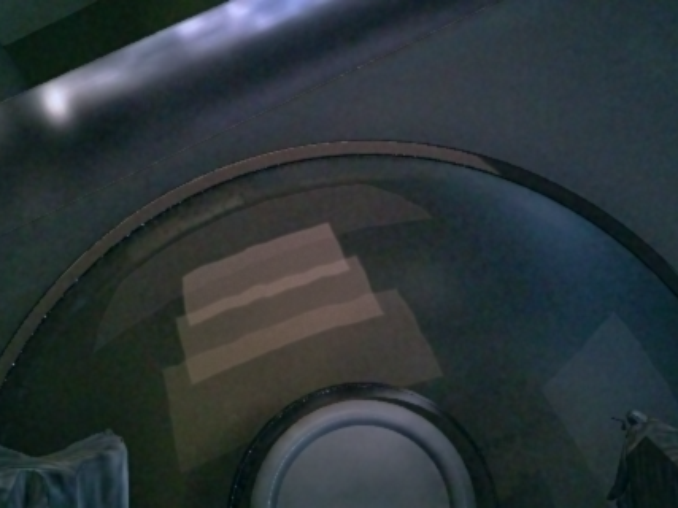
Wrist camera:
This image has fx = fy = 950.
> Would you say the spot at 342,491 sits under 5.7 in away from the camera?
yes
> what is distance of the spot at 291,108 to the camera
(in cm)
15.7 cm
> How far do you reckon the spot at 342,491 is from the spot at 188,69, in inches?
3.2 in
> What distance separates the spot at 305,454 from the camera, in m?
0.114 m
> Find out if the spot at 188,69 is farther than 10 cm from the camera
yes
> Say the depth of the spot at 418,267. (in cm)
13.7 cm
